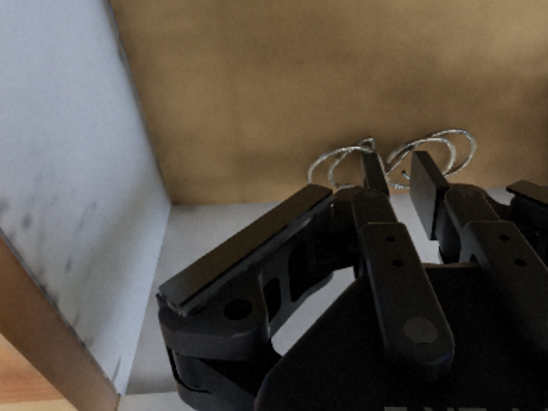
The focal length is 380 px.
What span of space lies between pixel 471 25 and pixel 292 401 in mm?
129

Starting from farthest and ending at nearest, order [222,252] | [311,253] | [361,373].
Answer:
1. [311,253]
2. [222,252]
3. [361,373]

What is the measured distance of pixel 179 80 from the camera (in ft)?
0.441

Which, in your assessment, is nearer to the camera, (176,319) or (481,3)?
(176,319)

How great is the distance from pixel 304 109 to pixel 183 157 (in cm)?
5.6

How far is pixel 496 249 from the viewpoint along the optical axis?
0.084 m

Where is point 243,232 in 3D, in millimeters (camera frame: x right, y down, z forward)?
(-7, 7, 103)

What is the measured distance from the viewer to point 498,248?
8.5cm

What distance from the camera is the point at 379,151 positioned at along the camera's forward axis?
17.0 cm

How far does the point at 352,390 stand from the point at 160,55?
4.47 inches

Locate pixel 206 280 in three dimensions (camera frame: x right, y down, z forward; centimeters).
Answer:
(-1.4, 1.6, 8.8)

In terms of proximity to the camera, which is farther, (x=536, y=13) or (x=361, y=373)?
(x=536, y=13)

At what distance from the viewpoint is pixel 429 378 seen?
0.065 metres

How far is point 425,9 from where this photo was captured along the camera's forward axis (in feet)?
0.382

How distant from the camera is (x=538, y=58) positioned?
0.134 m

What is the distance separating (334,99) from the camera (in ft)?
0.475

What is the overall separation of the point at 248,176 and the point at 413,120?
0.257 ft

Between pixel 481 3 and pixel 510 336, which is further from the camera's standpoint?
pixel 481 3

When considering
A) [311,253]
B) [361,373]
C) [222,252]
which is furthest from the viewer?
[311,253]

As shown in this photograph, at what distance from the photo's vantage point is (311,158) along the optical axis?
171 mm

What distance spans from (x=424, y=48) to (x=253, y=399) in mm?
122

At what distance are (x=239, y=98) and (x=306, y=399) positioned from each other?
0.106 m

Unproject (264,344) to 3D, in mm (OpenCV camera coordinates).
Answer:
(-1, 29, 85)
